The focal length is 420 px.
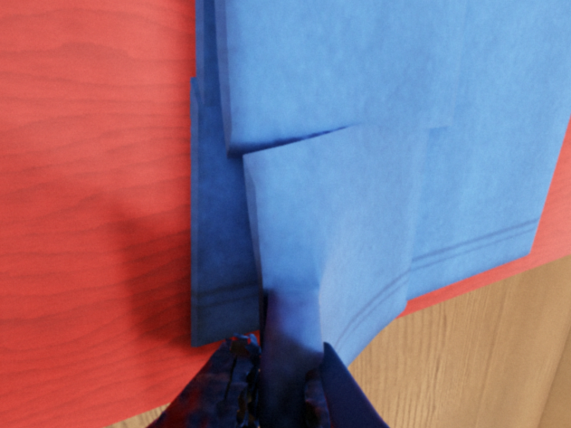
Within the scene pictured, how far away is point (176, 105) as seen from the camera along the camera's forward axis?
0.326 ft

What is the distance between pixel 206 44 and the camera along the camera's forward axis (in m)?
0.093

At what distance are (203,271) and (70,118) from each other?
50 mm

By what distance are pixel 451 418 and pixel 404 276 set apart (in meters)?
0.427

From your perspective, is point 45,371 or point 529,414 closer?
point 45,371

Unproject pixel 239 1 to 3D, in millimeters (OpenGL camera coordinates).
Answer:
(-9, 40, -78)

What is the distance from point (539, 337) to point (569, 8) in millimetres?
496

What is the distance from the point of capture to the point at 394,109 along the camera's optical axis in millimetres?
111

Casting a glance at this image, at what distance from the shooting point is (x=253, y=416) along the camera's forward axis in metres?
0.083

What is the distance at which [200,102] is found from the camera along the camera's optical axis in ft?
0.319

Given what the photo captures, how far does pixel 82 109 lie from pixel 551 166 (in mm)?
176

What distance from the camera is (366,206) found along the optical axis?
11.3cm

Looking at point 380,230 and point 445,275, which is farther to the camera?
point 445,275

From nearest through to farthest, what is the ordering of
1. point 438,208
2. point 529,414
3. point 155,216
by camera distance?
point 155,216 → point 438,208 → point 529,414

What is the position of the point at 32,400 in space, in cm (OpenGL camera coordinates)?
(-6.6, -4.9, -10.9)

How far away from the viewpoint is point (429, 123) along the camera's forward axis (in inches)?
4.91

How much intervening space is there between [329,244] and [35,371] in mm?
82

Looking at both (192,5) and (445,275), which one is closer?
(192,5)

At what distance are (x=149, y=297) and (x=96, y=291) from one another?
0.014 metres

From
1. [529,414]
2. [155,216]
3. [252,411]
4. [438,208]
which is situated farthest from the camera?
[529,414]

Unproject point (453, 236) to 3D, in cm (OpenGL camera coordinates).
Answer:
(6.3, -0.9, -15.8)

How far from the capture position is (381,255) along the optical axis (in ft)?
0.427

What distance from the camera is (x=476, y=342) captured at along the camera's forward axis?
447 mm
